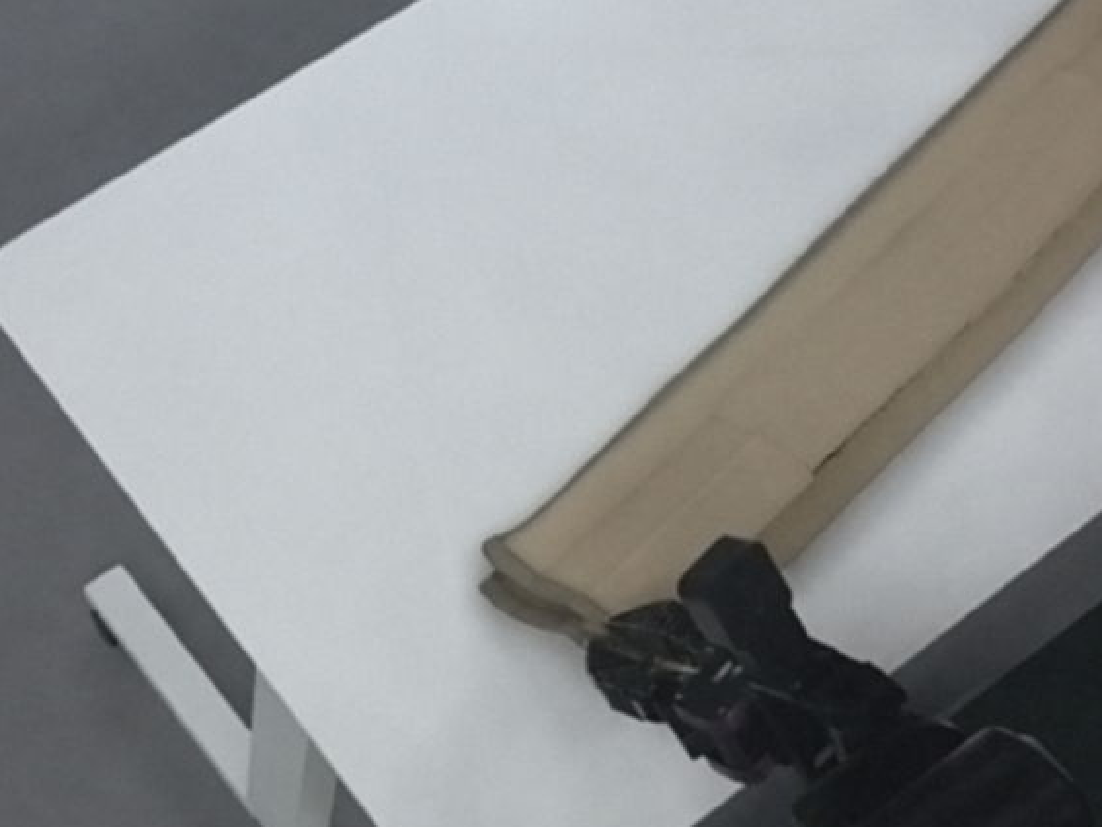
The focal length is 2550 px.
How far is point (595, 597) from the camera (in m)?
1.631
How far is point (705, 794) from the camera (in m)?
1.639
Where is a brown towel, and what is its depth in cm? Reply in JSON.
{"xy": [861, 303], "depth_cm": 178.9}
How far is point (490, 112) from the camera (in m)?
1.858
